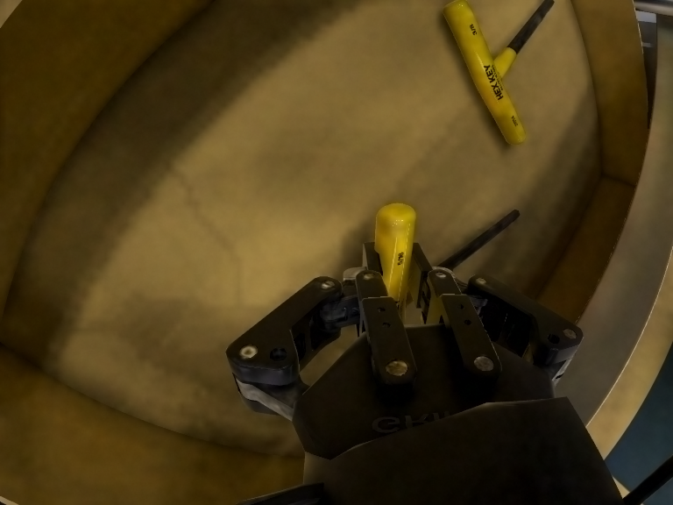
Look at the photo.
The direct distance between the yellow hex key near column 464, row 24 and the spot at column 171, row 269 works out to 23.5 cm.
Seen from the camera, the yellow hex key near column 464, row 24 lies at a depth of 13.8 cm.
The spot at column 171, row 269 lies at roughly 13.8 cm from the camera.
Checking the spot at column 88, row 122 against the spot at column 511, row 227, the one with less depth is the spot at column 88, row 122.
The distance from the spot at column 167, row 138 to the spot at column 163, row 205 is 3.3 cm.
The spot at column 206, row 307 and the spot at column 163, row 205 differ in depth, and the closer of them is the spot at column 163, row 205.
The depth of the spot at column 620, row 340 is 9.3 cm.
